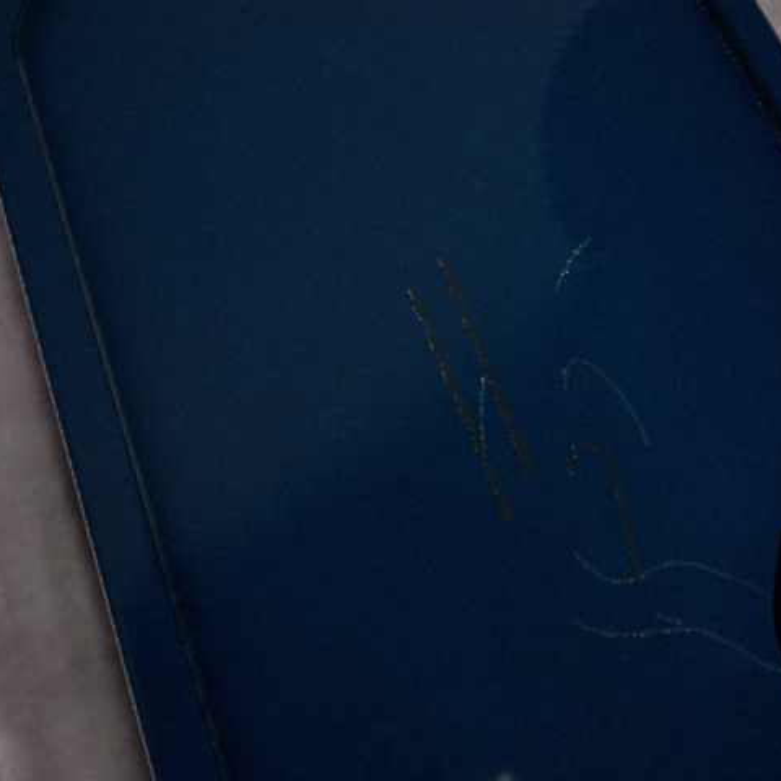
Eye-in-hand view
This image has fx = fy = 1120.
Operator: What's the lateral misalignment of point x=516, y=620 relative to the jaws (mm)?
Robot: 27 millimetres to the right, roughly.
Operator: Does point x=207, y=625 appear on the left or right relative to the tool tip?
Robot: From what I can see, left.
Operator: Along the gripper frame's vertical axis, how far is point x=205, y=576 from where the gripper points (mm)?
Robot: Move the gripper 36 millimetres down.
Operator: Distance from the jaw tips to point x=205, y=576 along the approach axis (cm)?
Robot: Approx. 7.4 centimetres.
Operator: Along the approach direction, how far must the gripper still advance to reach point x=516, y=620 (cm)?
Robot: Looks like 7.4 centimetres.
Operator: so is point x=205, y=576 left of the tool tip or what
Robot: Yes
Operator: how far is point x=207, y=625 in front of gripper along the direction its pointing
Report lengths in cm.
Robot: It's 6.9 centimetres.
